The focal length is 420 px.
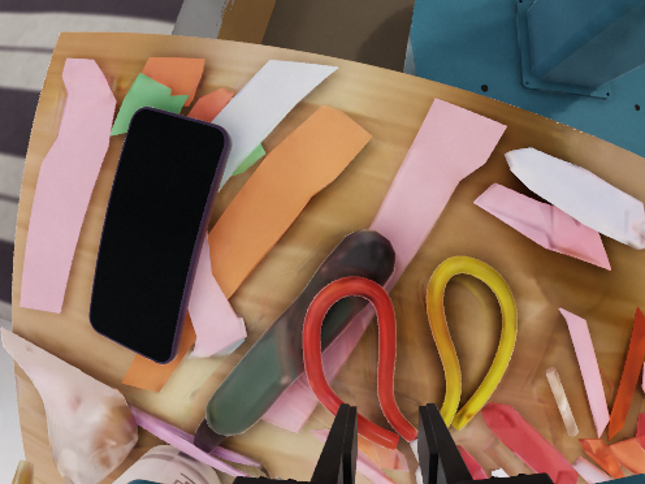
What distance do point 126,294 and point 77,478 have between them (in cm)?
14.0

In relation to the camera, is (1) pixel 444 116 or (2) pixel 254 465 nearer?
(1) pixel 444 116

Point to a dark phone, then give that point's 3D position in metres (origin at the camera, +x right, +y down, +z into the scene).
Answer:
(163, 189), at (-0.093, -0.031, 0.230)

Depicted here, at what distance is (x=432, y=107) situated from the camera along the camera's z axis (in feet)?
0.71

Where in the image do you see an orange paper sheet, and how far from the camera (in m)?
(312, 172), 0.226 m

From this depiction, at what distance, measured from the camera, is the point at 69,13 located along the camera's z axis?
21.75 inches

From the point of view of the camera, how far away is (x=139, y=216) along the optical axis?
0.23 metres

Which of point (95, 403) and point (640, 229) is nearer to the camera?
point (640, 229)

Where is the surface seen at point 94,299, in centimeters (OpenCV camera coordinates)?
(-15.1, 3.5, 24.6)

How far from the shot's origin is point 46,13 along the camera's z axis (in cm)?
55.1

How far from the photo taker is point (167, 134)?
227mm

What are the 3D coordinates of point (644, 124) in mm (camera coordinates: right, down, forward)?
(585, -232, 590)

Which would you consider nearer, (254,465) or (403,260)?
(403,260)

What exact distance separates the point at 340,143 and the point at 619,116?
666 millimetres

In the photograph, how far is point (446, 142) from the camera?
216mm

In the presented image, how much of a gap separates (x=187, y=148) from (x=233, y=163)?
0.03 metres

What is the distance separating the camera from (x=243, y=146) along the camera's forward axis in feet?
0.76

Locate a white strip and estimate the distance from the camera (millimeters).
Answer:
(610, 215), 203 millimeters

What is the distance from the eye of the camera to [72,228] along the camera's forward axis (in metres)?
0.25

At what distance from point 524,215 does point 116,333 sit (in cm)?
25.9
